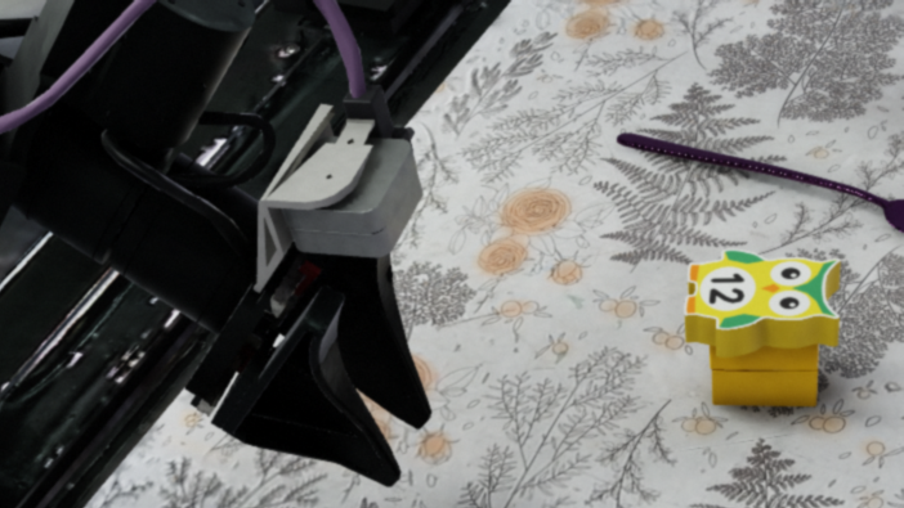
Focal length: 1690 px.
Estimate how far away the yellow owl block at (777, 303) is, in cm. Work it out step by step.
Actual size ≈ 6.5 cm
Endpoints: (685, 302), (829, 305)
Apparent size = √((829 - 685)² + (305 - 302)²) = 144 px
Depth = focal length · actual size / apparent size = 1690 · 6.5 / 144 = 76.3 cm
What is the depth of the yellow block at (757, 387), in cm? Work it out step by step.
Actual size ≈ 5.0 cm
Endpoints: (712, 387), (817, 387)
Apparent size = 817 - 712 = 105 px
Depth = focal length · actual size / apparent size = 1690 · 5.0 / 105 = 80.5 cm
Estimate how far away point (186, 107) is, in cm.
66.0
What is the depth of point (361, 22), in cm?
111.7
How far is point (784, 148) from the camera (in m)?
0.960
